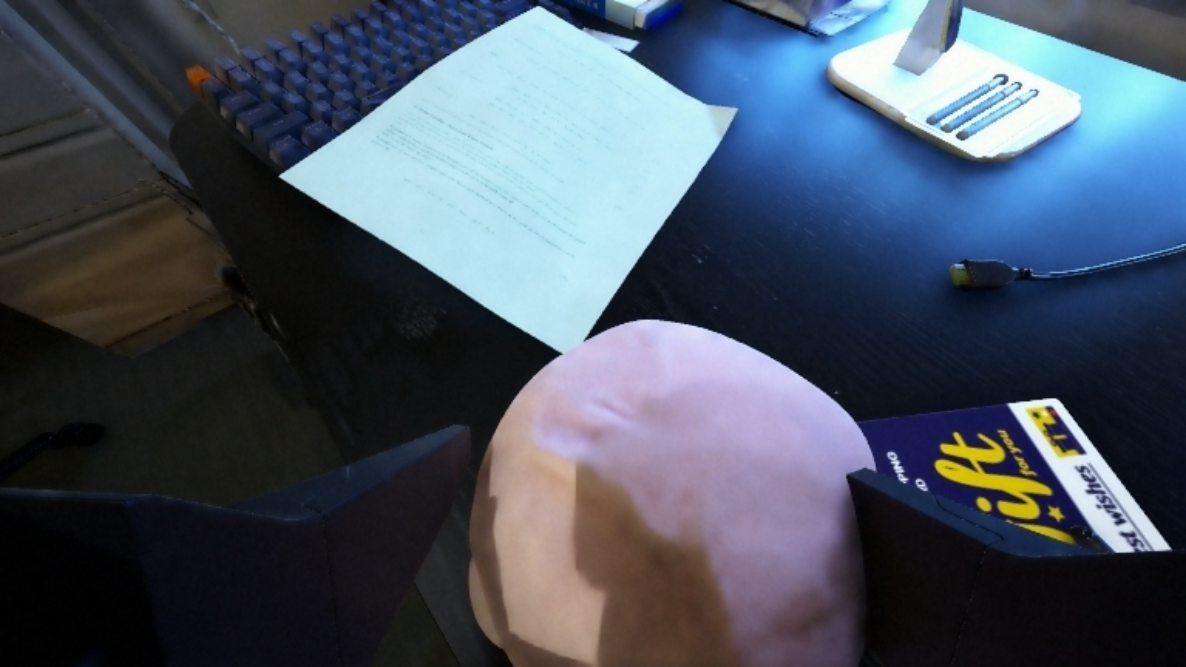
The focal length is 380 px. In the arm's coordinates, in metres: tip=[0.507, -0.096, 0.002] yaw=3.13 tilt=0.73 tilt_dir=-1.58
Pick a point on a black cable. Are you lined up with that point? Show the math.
Black cable: pixel (964, 277)
Spot straight below the gripper: (615, 475)
Gap right in the image: about 0.226 m
Gap up in the image: about 0.140 m
Image right, in the arm's axes = (cos(yaw), sin(yaw)) = (cos(3.13), sin(3.13)) = (-1.000, 0.012)
Image up, in the arm's axes = (-sin(yaw), cos(yaw)) = (-0.012, -1.000)
Move = gap right * image right + gap up * image up = 0.226 * (-1.000, 0.012) + 0.140 * (-0.012, -1.000) = (-0.228, -0.137) m
New position = tip + move = (0.507, -0.096) + (-0.228, -0.137) = (0.279, -0.233) m
Distance to move = sqrt((-0.228)^2 + (-0.137)^2) = 0.266 m
Lined up (within 0.02 m)? 0.266 >= 0.02, so no
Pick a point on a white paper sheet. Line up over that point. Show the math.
White paper sheet: pixel (542, 107)
Spot straight below the gripper: (615, 475)
Gap right in the image: about -0.060 m
Gap up in the image: about 0.282 m
Image right, in the arm's axes = (cos(yaw), sin(yaw)) = (cos(3.13), sin(3.13)) = (-1.000, 0.012)
Image up, in the arm's axes = (-sin(yaw), cos(yaw)) = (-0.012, -1.000)
Move = gap right * image right + gap up * image up = -0.060 * (-1.000, 0.012) + 0.282 * (-0.012, -1.000) = (0.057, -0.283) m
New position = tip + move = (0.507, -0.096) + (0.057, -0.283) = (0.564, -0.379) m
Distance to move = sqrt(0.057^2 + (-0.283)^2) = 0.289 m
Already lined up (within 0.02 m)? 0.289 >= 0.02, so no
